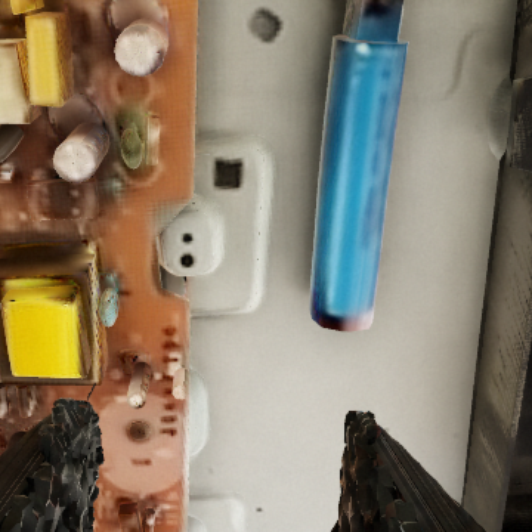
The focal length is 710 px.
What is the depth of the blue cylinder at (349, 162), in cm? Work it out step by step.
Actual span ≈ 1.7 cm
Edge pixels: (320, 159), (391, 168)
Span in the image = sqrt((391 - 320)^2 + (168 - 159)^2) = 72 px
Depth = focal length * actual span / span in the image = 710 * 1.7 / 72 = 16.8 cm
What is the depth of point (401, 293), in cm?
20.7
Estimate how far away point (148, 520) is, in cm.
21.8
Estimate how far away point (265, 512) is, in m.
0.24
